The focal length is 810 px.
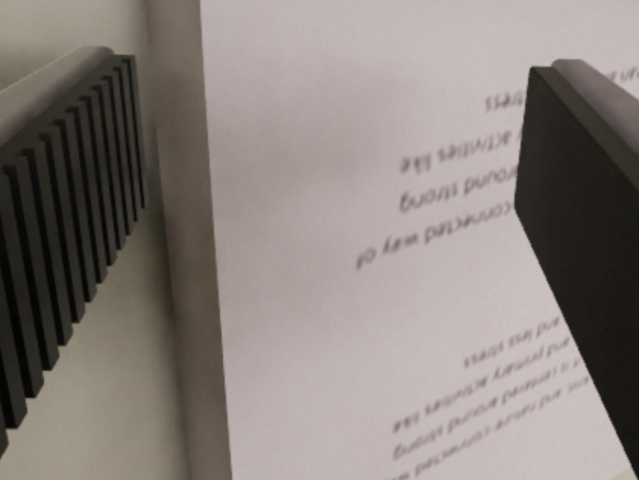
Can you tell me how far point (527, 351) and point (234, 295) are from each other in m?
0.093

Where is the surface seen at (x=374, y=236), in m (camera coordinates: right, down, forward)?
(0.011, -0.001, 0.157)

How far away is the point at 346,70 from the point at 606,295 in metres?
0.078

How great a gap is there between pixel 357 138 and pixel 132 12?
4.3cm

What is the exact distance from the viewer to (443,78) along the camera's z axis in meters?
0.151

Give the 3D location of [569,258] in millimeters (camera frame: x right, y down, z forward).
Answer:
(26, 2, 82)

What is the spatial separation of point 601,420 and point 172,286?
145 millimetres

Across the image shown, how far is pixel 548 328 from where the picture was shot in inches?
8.04

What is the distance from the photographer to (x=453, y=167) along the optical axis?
0.162 m

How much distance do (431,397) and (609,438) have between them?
9.0cm

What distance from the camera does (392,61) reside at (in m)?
0.143

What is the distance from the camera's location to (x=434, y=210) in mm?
164

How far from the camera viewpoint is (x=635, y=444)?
63 mm

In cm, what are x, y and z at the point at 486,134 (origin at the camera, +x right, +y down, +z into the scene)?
(3.5, -2.2, 16.4)

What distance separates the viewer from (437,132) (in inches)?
6.14

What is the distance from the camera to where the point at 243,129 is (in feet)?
0.429

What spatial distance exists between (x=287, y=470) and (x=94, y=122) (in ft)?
0.327

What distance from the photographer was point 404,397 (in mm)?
180
